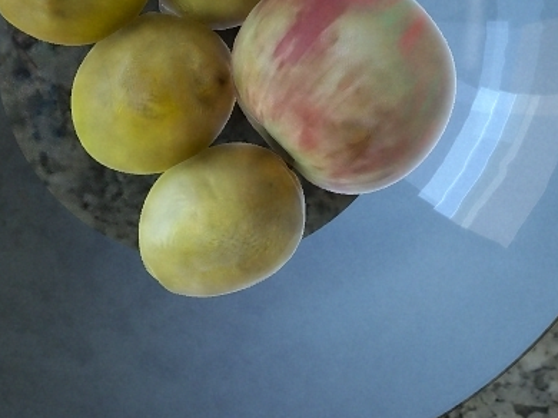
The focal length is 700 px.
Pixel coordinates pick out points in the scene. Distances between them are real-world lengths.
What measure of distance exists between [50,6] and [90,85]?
0.102 feet

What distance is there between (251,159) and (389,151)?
2.16 inches

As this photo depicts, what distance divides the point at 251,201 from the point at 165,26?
7.2 centimetres

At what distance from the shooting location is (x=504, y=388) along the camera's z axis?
358 millimetres

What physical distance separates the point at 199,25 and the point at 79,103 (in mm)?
55

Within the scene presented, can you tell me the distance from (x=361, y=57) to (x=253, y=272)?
0.089m

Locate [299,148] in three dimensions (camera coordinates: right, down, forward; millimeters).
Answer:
(7, -21, 242)

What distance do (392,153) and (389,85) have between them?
2.5 centimetres

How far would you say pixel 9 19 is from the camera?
0.252 m

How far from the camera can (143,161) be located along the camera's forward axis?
10.32 inches

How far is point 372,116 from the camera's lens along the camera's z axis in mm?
231

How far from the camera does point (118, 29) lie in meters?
0.263

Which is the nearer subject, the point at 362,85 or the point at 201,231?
the point at 362,85

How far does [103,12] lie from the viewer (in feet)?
0.815

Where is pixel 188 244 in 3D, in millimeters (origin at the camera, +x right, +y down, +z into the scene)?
(-33, 13, 255)

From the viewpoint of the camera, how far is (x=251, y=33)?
24.5 cm

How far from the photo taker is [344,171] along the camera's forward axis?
245mm

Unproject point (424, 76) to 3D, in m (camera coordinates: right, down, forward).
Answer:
(0.047, -0.044, 0.235)

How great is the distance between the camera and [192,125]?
258 mm
